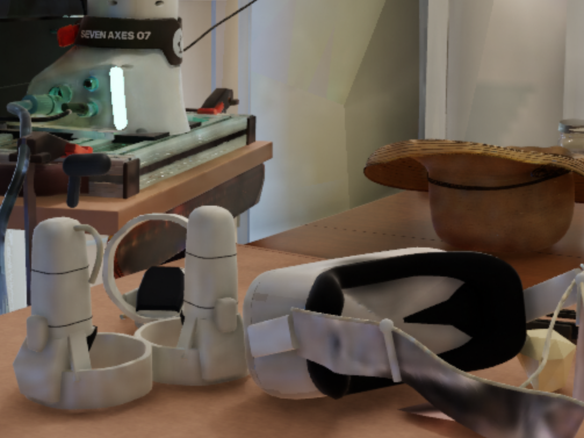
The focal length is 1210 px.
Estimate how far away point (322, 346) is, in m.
0.751
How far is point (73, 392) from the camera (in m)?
0.811
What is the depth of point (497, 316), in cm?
85.0
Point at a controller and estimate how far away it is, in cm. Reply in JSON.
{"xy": [137, 303], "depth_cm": 99.2}
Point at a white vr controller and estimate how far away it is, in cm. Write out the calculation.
Pixel: (69, 359)
Opposite edges: (82, 224), (82, 408)
Size in pixels = 408 − 224 = 184 px
Real size ≈ 12.4 cm
Depth = focal length × real size ÷ size in pixels = 1210 × 12.4 ÷ 184 = 81.5 cm
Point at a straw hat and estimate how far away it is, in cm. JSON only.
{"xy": [470, 186], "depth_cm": 129.9}
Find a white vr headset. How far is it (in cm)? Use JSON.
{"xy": [474, 324], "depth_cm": 85.9}
